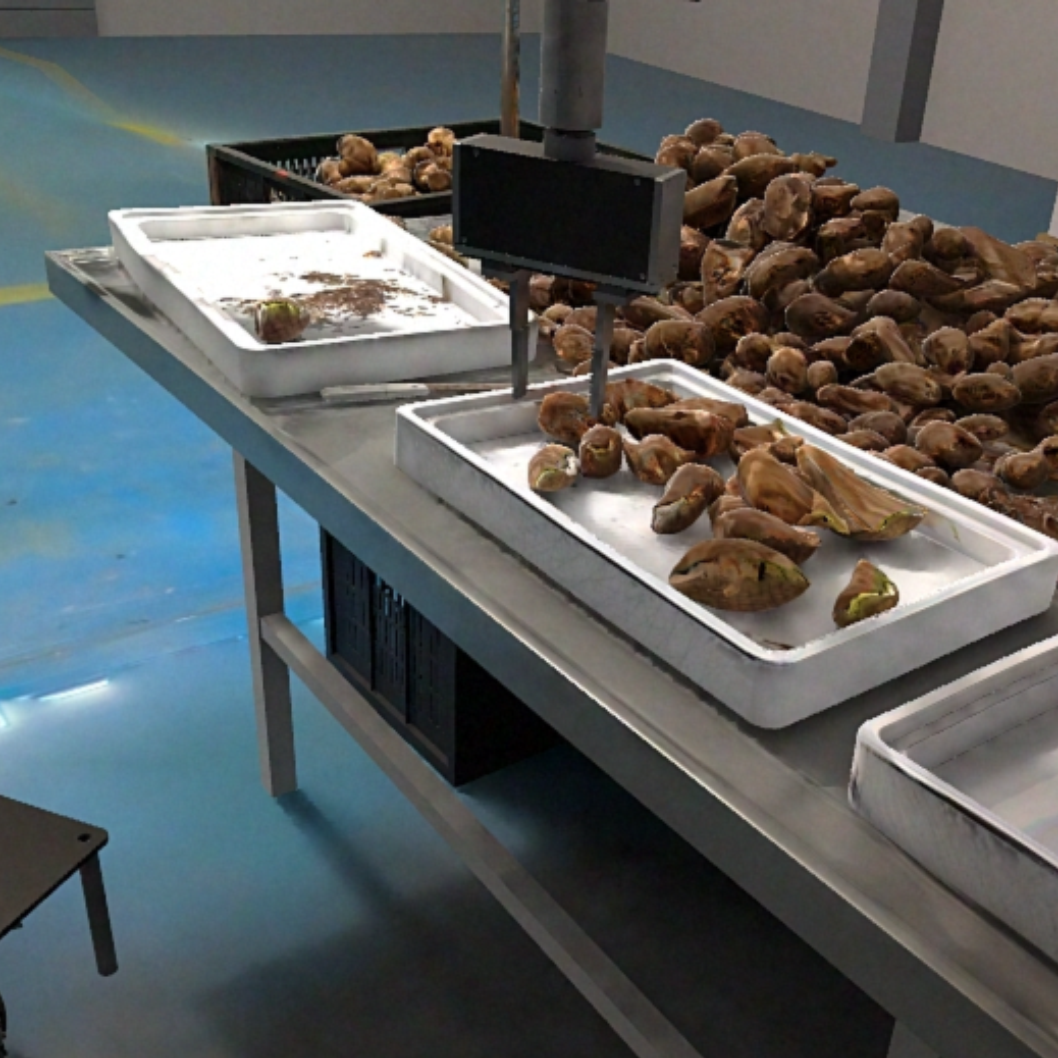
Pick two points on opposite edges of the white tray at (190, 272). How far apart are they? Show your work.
Actual size ~ 34.6 cm
Edges: (155, 305), (499, 289)
Size in the image = sqrt((499 - 155)**2 + (305 - 289)**2) = 344 px
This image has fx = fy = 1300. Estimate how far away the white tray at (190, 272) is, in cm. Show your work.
Distance = focal length * actual size / size in the image = 1300 * 34.6 / 344 = 130.8 cm
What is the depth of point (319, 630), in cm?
226.0
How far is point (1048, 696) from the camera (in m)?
0.804
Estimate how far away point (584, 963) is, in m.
1.244
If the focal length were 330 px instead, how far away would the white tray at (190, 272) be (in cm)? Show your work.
Distance = focal length * actual size / size in the image = 330 * 34.6 / 344 = 33.2 cm
